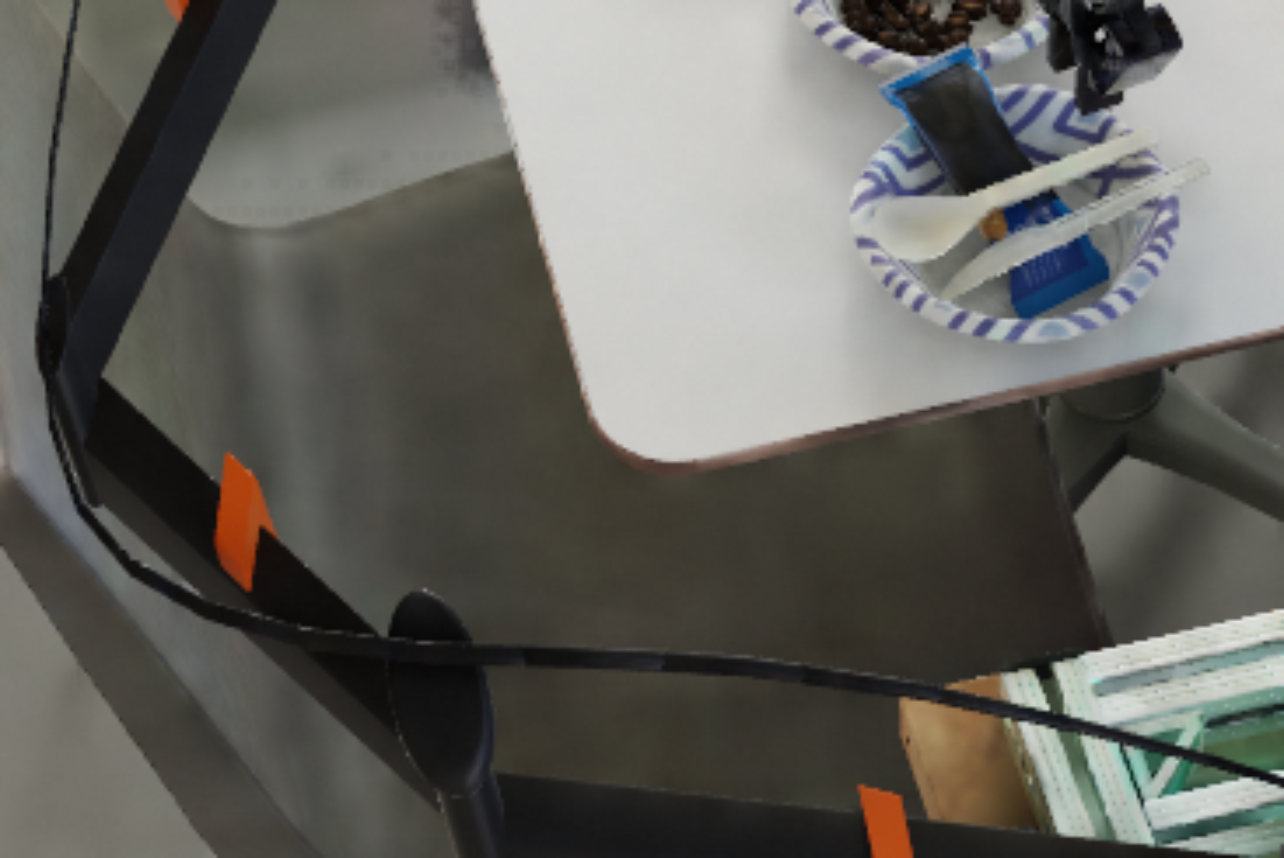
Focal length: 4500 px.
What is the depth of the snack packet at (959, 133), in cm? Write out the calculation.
Real span ≈ 6.9 cm
Edges: (921, 63), (986, 184)
Apparent span = √((986 − 921)² + (184 − 63)²) = 137 px
Depth = focal length × real span / apparent span = 4500 × 6.9 / 137 = 226.6 cm
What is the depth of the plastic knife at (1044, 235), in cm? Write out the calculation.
Real span ≈ 13.1 cm
Edges: (951, 281), (1203, 159)
Apparent span = √((1203 − 951)² + (281 − 159)²) = 280 px
Depth = focal length × real span / apparent span = 4500 × 13.1 / 280 = 210.5 cm
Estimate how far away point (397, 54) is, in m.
3.239
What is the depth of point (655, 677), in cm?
238.8
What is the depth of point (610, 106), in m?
2.228
